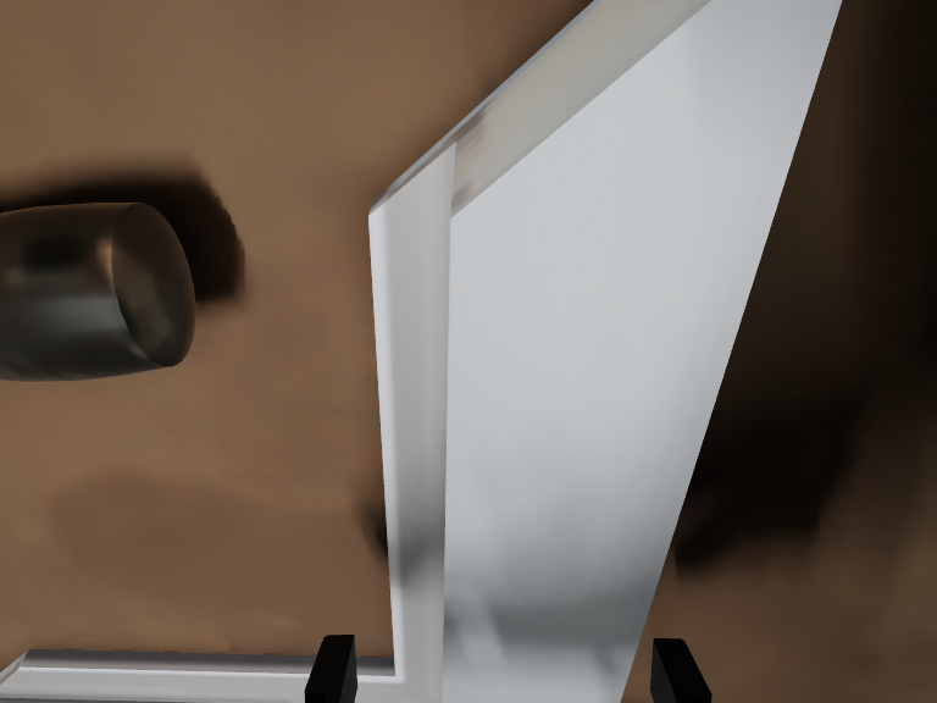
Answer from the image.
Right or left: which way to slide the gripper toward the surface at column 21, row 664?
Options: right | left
left
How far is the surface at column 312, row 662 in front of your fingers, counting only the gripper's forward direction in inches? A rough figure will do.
2 inches
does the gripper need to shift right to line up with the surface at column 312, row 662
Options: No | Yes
No
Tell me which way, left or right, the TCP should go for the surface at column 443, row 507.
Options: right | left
left
